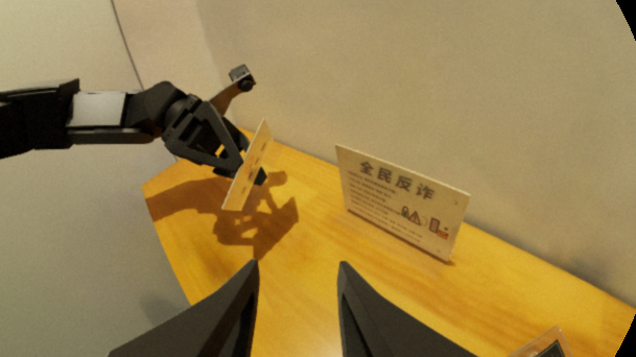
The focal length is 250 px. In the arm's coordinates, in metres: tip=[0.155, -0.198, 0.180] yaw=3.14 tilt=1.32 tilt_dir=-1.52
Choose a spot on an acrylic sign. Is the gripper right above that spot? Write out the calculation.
Acrylic sign: at (387, 200)
Spot straight below the gripper: (334, 345)
Offset right in the image ≈ 0.074 m
Offset up in the image ≈ 0.127 m
Image right, in the arm's axes = (cos(yaw), sin(yaw)) = (cos(3.14), sin(3.14)) = (-1.000, 0.002)
Image up, in the arm's axes = (-sin(yaw), cos(yaw)) = (-0.002, -1.000)
Move = offset right * image right + offset up * image up = 0.074 * (-1.000, 0.002) + 0.127 * (-0.002, -1.000) = (-0.074, -0.127) m
New position = tip + move = (0.155, -0.198) + (-0.074, -0.127) = (0.081, -0.325) m
Distance to move = sqrt((-0.074)^2 + (-0.127)^2) = 0.147 m
Lined up (within 0.02 m)? 0.147 >= 0.02, so no
